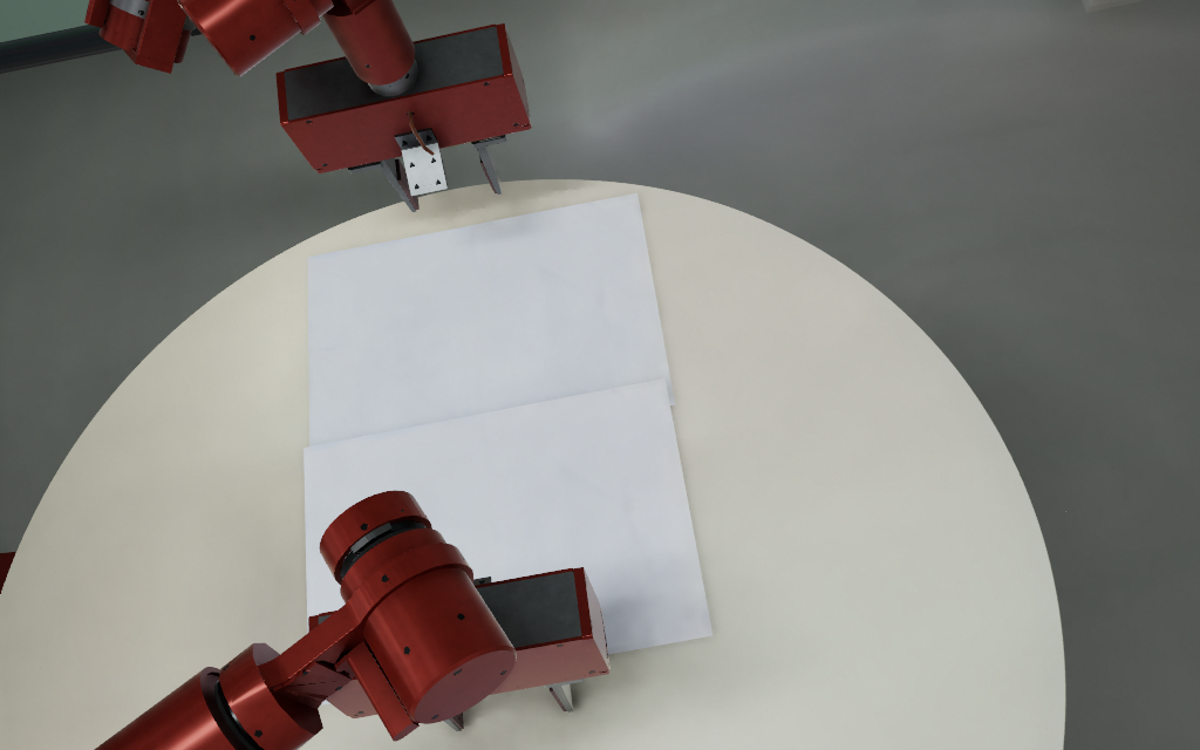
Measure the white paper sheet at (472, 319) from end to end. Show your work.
Actual size: about 29.1 cm
Edge pixels: (308, 338), (655, 299)
Size in pixels = sqrt((655 - 308)^2 + (338 - 299)^2) = 349 px
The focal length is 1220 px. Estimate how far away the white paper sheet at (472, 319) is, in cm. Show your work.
Depth = focal length * actual size / size in pixels = 1220 * 29.1 / 349 = 101.7 cm
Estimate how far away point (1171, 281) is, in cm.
168.6
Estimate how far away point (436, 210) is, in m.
1.063
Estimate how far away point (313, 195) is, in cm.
198.6
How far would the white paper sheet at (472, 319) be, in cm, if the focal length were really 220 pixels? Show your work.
Depth = focal length * actual size / size in pixels = 220 * 29.1 / 349 = 18.3 cm
